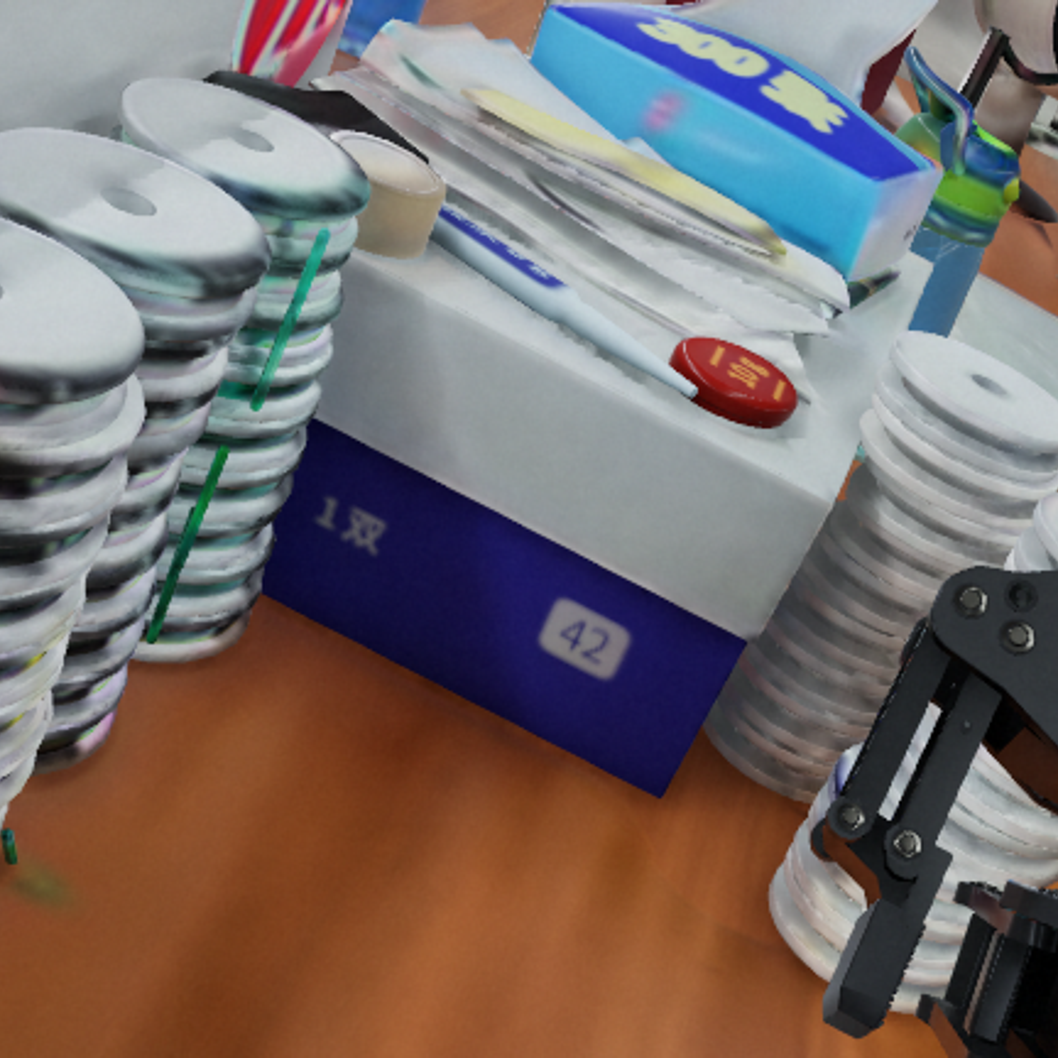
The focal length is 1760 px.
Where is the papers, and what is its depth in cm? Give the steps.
Location: (468, 96)
Opposite edges: (372, 40), (793, 336)
Size in the image = sqrt((793 - 372)**2 + (336 - 40)**2) = 515 px
Physical size ~ 18.1 cm
Depth = focal length * physical size / size in the image = 1760 * 18.1 / 515 = 61.9 cm
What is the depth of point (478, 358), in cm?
52.2
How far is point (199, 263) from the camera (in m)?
0.402
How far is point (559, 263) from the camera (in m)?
0.586
